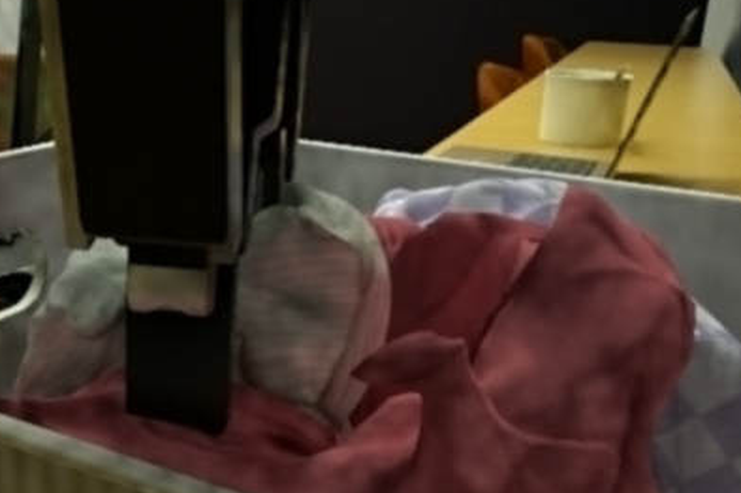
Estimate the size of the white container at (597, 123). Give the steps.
Physical size ≈ 11.4 cm
Edges: (543, 104), (624, 113)
Size in the image = √((624 - 543)² + (113 - 104)²) = 81 px
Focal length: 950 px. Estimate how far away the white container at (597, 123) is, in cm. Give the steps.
Depth = focal length · physical size / size in the image = 950 · 11.4 / 81 = 133.7 cm
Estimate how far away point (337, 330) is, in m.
0.228
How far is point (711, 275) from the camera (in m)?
0.363
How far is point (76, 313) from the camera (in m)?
0.214
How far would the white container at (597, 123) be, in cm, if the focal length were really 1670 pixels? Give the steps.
Depth = focal length · physical size / size in the image = 1670 · 11.4 / 81 = 235.0 cm
